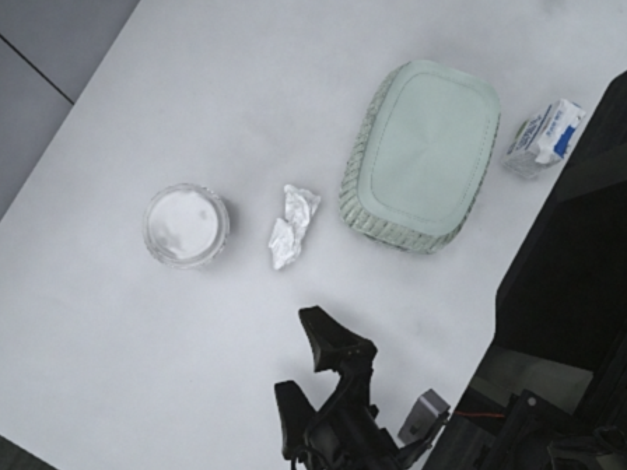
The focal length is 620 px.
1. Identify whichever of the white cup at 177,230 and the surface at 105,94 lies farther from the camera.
The surface at 105,94.
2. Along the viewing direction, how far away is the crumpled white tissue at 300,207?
29.4in.
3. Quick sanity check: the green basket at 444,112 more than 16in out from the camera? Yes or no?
Yes.
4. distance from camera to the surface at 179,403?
29.4in.
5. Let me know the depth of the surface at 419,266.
30.3in.
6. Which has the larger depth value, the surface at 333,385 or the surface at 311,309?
The surface at 333,385.
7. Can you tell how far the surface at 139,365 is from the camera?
29.5in.
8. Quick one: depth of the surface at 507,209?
30.8in.
